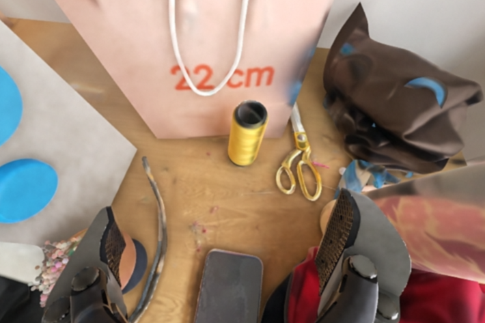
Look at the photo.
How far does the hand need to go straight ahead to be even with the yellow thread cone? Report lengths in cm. About 11cm.
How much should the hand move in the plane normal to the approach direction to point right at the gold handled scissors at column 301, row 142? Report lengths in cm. Shift 13cm to the right and 8cm down.
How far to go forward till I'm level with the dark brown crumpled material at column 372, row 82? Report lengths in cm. Something like 23cm.
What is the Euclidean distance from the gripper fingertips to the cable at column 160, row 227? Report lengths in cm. About 20cm from the cable at column 160, row 227.
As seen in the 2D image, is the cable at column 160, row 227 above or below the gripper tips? The cable at column 160, row 227 appears below the gripper tips in the 2D image.
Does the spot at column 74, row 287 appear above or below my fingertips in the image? The spot at column 74, row 287 appears below the fingertips in the image.
